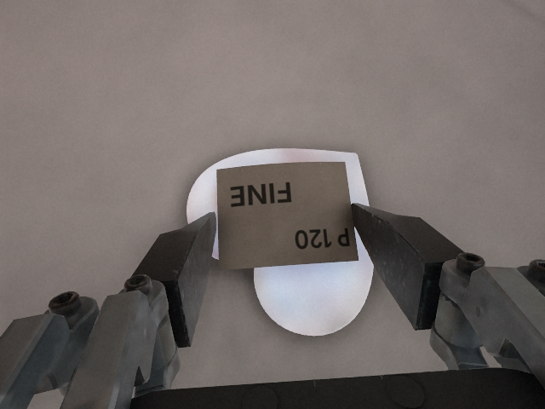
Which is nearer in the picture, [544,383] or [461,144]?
[544,383]

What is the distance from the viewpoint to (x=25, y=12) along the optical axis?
168 millimetres

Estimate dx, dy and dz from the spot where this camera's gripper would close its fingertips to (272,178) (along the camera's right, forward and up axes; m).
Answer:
(-0.005, -0.002, 0.015)

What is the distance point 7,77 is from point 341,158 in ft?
0.583

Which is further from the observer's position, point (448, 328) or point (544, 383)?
point (448, 328)

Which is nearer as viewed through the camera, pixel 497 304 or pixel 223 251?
pixel 497 304

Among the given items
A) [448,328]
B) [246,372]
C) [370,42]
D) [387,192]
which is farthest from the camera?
[370,42]

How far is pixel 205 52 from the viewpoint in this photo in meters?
0.162

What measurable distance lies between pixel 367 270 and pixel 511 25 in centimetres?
16.6

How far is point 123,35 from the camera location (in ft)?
0.540

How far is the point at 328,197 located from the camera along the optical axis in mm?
129

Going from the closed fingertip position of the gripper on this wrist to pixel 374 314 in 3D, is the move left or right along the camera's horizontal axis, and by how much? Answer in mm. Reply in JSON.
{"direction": "right", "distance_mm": 39}

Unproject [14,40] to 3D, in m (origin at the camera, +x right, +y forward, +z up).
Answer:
(-0.140, 0.163, 0.089)

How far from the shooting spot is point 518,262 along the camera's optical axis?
0.136 metres

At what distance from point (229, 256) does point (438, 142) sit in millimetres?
118

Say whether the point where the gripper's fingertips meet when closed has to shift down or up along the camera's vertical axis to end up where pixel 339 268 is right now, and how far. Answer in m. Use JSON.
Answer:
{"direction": "down", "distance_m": 0.023}

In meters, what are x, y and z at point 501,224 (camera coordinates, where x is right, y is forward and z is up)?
(0.108, 0.141, -0.009)

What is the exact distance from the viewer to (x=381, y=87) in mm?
158

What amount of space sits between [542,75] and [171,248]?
0.681 feet

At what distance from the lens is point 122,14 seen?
0.168 m

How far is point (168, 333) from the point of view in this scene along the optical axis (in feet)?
0.214

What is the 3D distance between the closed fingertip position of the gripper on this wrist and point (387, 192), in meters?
0.053

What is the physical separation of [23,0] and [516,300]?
0.253m

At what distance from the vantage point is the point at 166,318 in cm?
6.5

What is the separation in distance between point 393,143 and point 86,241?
6.05 inches

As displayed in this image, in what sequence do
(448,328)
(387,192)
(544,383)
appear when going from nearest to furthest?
(544,383), (448,328), (387,192)

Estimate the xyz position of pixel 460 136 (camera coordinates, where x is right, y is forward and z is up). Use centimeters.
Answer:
(9.5, 15.2, 3.4)
